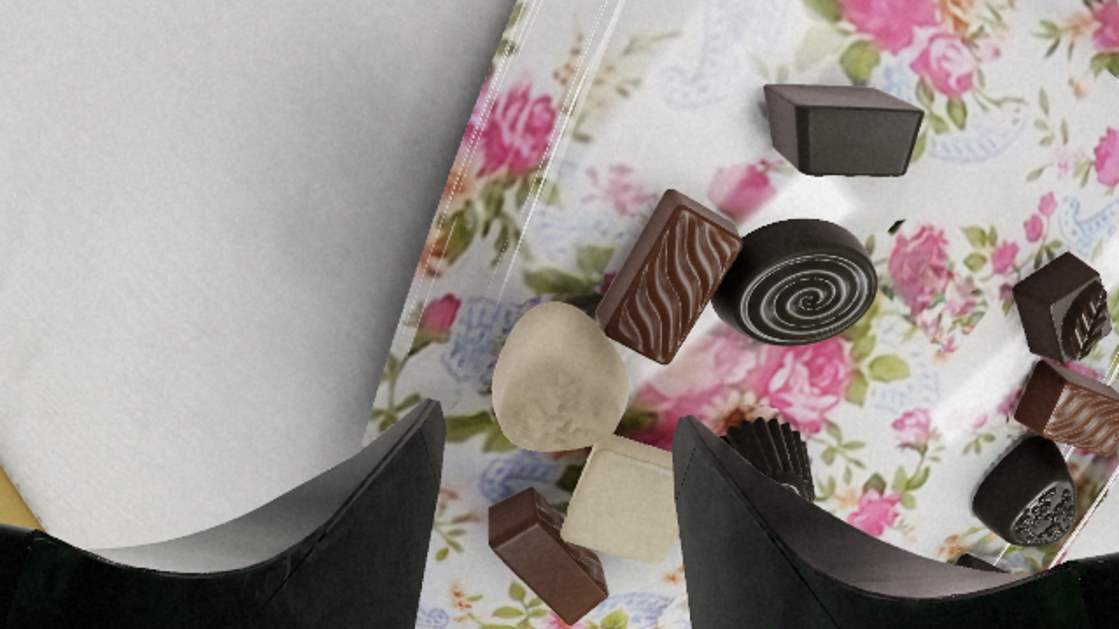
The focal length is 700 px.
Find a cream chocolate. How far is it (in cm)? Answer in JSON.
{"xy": [534, 370], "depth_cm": 14.4}
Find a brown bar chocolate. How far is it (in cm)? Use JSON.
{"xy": [654, 300], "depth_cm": 14.5}
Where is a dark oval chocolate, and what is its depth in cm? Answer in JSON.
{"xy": [766, 288], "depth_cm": 14.2}
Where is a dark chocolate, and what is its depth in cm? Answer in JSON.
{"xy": [867, 139], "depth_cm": 12.0}
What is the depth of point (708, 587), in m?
0.11
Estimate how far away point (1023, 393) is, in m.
0.17
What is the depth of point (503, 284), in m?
0.16
